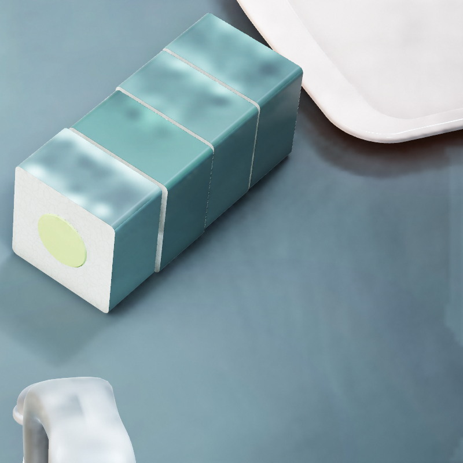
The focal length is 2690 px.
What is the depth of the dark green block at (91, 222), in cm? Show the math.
True size ≈ 5.0 cm
Edge pixels: (15, 171), (155, 265)
Size in pixels = sqrt((155 - 15)^2 + (265 - 171)^2) = 169 px
Distance from the camera = focal length * true size / size in pixels = 2690 * 5.0 / 169 = 79.6 cm
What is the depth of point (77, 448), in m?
0.582
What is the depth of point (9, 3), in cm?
85.9
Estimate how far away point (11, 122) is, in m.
0.823
